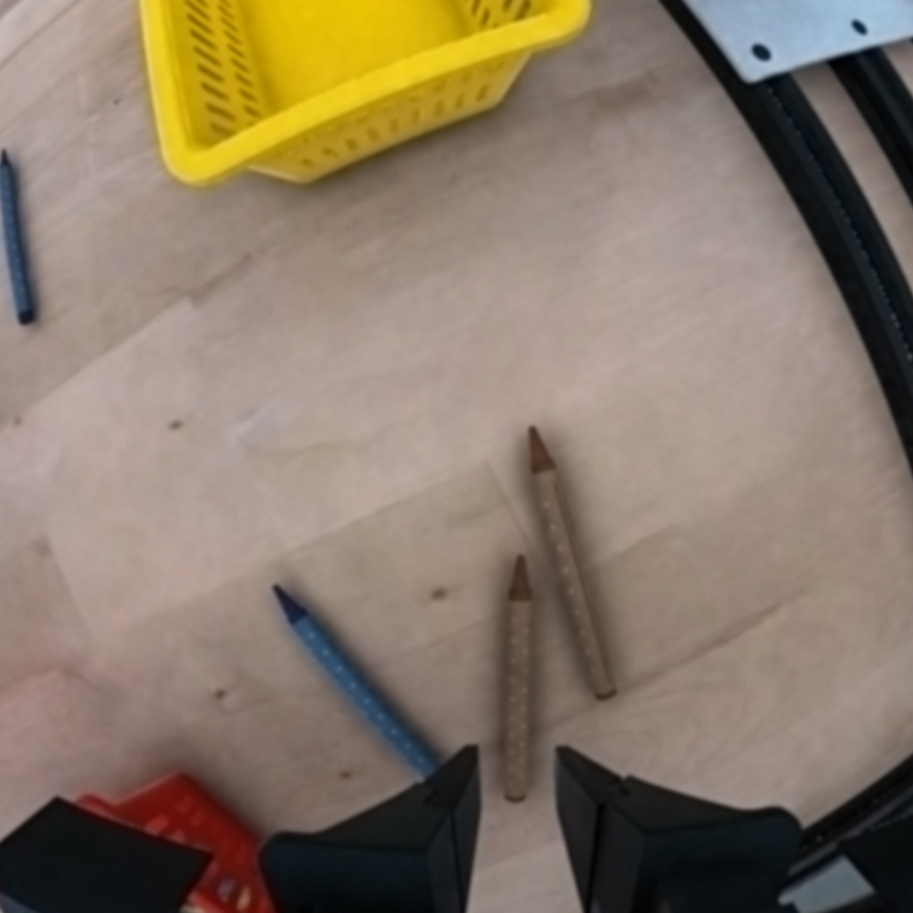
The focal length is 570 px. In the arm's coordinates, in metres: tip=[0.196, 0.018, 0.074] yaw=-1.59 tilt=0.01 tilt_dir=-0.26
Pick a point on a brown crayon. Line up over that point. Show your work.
Brown crayon: pixel (521, 734)
Spot straight below the gripper: (513, 712)
Gap right in the picture ~ 0.002 m
Gap up in the picture ~ -0.009 m
Picture right, in the arm's axes = (cos(yaw), sin(yaw)) = (cos(-1.59), sin(-1.59)) = (-0.019, -1.000)
Picture up, in the arm's axes = (-sin(yaw), cos(yaw)) = (1.000, -0.019)
Move = gap right * picture right + gap up * picture up = 0.002 * (-0.019, -1.000) + (-0.009) * (1.000, -0.019) = (-0.009, -0.002) m
Target = tip + move = (0.196, 0.018) + (-0.009, -0.002) = (0.187, 0.016) m
Length of the move = sqrt((-0.009)**2 + (-0.002)**2) = 0.009 m
Already lined up (within 0.02 m)? 0.009 < 0.02, so yes
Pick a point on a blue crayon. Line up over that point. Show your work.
Blue crayon: pixel (3, 183)
Spot straight below the gripper: (513, 712)
Gap right in the picture ~ -0.220 m
Gap up in the picture ~ 0.191 m
Picture right, in the arm's axes = (cos(yaw), sin(yaw)) = (cos(-1.59), sin(-1.59)) = (-0.019, -1.000)
Picture up, in the arm's axes = (-sin(yaw), cos(yaw)) = (1.000, -0.019)
Move = gap right * picture right + gap up * picture up = -0.220 * (-0.019, -1.000) + 0.191 * (1.000, -0.019) = (0.195, 0.216) m
Target = tip + move = (0.196, 0.018) + (0.195, 0.216) = (0.391, 0.234) m
Length of the move = sqrt(0.195**2 + 0.216**2) = 0.291 m
Already lined up (within 0.02 m)? 0.291 >= 0.02, so no
